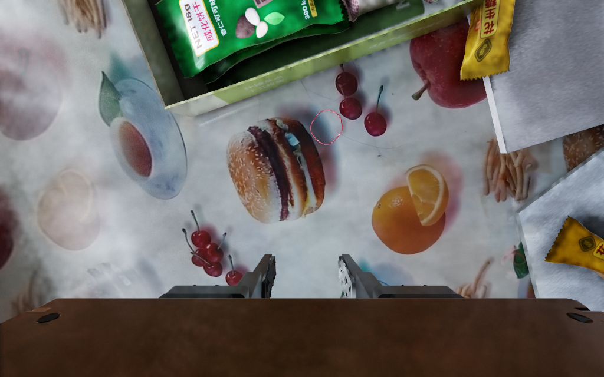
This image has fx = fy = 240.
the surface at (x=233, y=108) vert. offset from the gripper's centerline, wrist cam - Up by 11.8 cm.
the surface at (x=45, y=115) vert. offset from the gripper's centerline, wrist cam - Up by 11.4 cm.
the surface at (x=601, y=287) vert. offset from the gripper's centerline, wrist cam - Down by 4.7 cm.
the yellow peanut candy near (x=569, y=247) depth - 20.7 cm.
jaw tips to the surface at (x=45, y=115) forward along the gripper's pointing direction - 8.5 cm.
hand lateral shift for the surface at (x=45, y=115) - Left by 24.6 cm.
